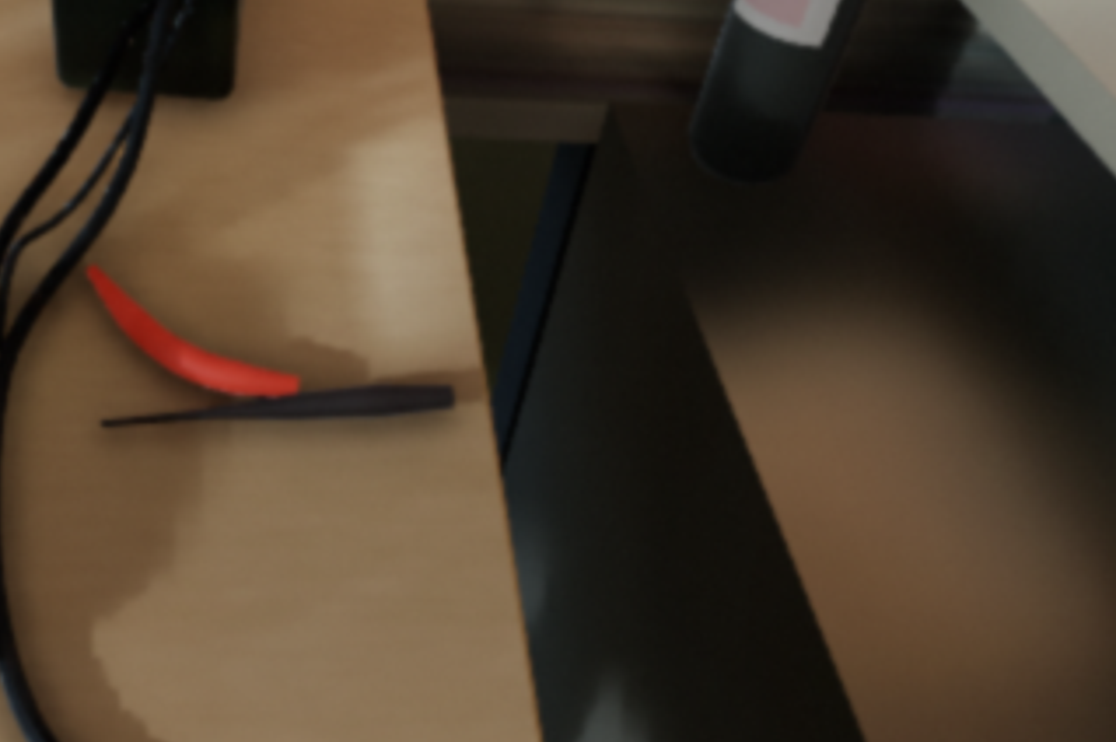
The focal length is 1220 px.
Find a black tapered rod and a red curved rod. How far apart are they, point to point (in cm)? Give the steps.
Black tapered rod: at (421, 400), depth ≈ 38.0 cm
Red curved rod: at (173, 351), depth ≈ 38.2 cm
Gap across the image ≈ 7.9 cm
Depth gap = 38.2 - 38.0 = 0.2 cm
Total distance = sqrt(gap across the image^2 + depth gap^2) = sqrt(7.9^2 + 0.2^2) = 7.9 cm
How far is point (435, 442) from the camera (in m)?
0.38
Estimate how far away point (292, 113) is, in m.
0.50
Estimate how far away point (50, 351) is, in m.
0.39
